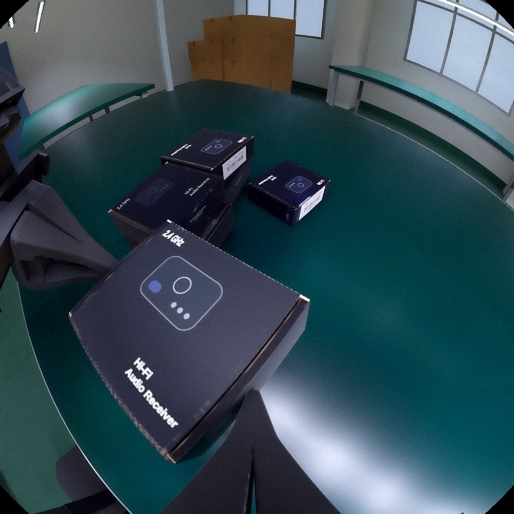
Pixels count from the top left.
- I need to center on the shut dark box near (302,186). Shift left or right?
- Right, no doubt.
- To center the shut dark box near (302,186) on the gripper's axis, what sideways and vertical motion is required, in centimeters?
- The gripper should go 7.5 cm right and 8.1 cm up.
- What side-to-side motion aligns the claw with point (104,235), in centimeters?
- Maybe 26.2 cm left.
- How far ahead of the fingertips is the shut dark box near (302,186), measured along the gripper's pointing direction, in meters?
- 0.312 m forward.
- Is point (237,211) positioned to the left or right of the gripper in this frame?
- Looks like left.
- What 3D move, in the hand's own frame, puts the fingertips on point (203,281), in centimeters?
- The TCP reaches point (203,281) after a tool-frame translation of 2.6 cm left, 4.2 cm up and 3.7 cm forward.
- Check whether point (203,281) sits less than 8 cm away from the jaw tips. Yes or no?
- Yes
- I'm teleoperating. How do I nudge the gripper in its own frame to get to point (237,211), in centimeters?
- The fingertips will meet point (237,211) after a gripper-frame move of 3.0 cm left, 3.9 cm up and 31.4 cm forward.
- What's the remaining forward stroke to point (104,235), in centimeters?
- Roughly 27.5 cm ahead of the tips.
